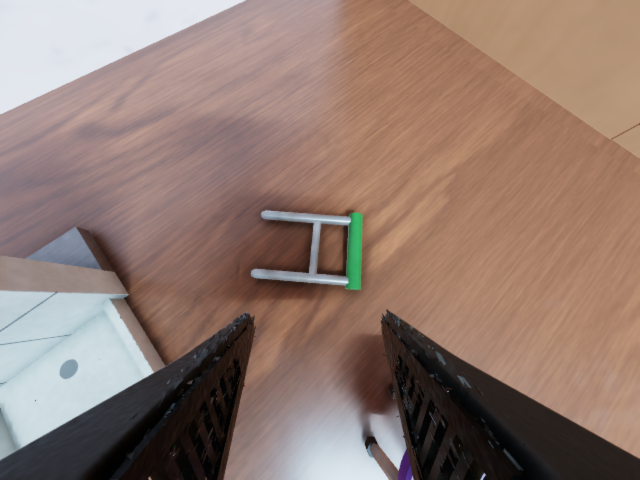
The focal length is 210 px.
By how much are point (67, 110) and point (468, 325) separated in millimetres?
422

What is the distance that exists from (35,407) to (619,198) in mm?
493

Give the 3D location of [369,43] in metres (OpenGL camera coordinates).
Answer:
(0.059, 0.234, -0.244)

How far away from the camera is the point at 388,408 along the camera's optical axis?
0.465 feet

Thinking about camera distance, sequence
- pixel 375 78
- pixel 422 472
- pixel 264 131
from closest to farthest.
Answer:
pixel 422 472 → pixel 264 131 → pixel 375 78

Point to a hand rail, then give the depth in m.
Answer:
(353, 260), 0.159 m

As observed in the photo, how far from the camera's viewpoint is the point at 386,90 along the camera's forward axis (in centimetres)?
22.4

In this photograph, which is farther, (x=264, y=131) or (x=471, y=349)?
(x=264, y=131)

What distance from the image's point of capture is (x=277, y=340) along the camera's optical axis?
152 millimetres

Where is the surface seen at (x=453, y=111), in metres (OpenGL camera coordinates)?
(0.141, 0.136, -0.217)

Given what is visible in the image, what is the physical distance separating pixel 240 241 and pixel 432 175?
186 mm

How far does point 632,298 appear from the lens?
166mm

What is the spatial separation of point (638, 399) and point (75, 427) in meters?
0.302

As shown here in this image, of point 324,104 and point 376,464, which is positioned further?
point 324,104

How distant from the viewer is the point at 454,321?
0.159 m

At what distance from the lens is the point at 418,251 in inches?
6.83

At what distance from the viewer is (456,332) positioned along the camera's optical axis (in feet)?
0.513

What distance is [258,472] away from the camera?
13.1 cm
